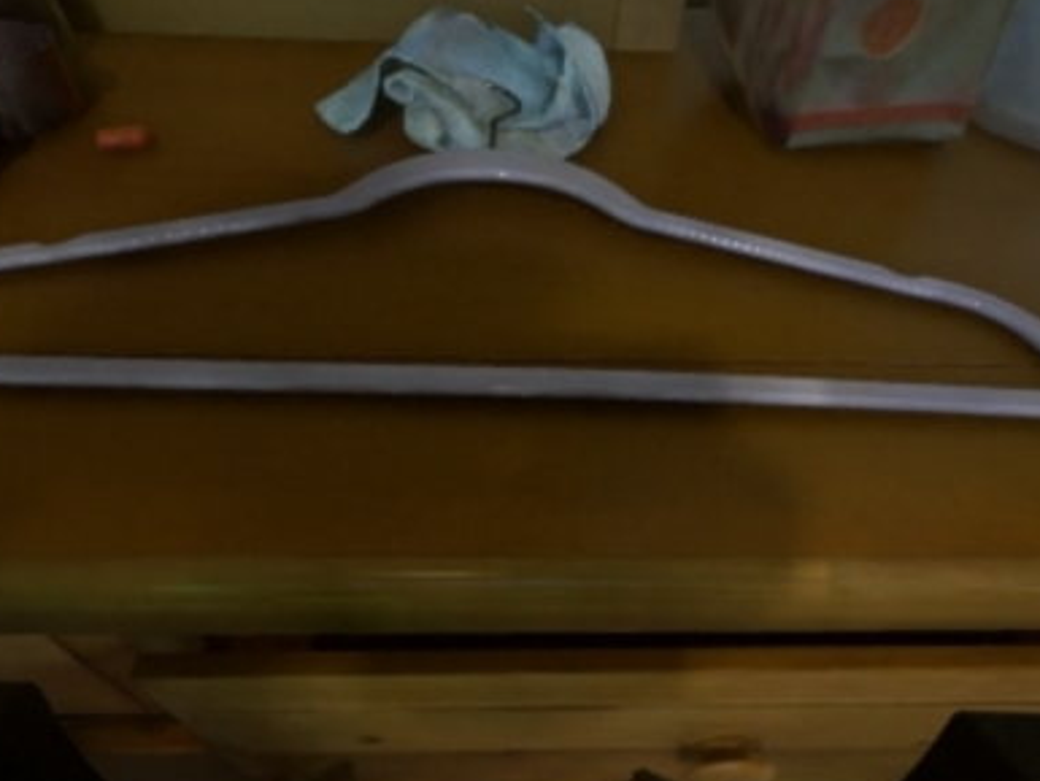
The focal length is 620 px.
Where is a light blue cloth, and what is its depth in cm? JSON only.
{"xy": [563, 109], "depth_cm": 32.0}
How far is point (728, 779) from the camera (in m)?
0.29
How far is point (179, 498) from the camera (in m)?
0.17
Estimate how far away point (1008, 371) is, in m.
0.22
